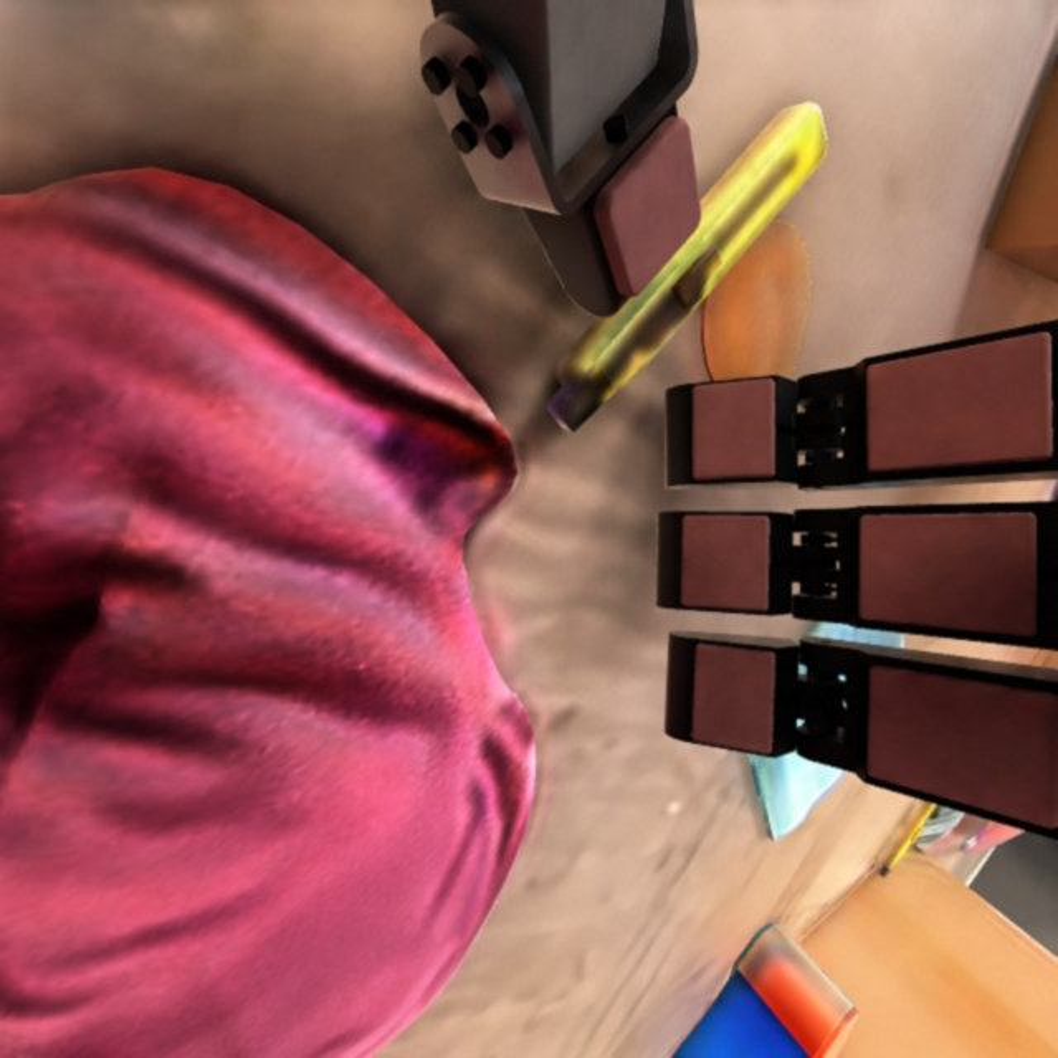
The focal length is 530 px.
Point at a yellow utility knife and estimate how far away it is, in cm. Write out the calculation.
Location: (668, 305)
Endpoints: (554, 418), (821, 115)
Span in the image = √((821 - 554)² + (418 - 115)²) = 404 px
Real span ≈ 10.0 cm
Distance from the camera = focal length · real span / span in the image = 530 · 10.0 / 404 = 13.1 cm
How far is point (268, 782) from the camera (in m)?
0.10
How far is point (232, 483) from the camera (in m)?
0.08
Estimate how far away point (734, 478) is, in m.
0.13
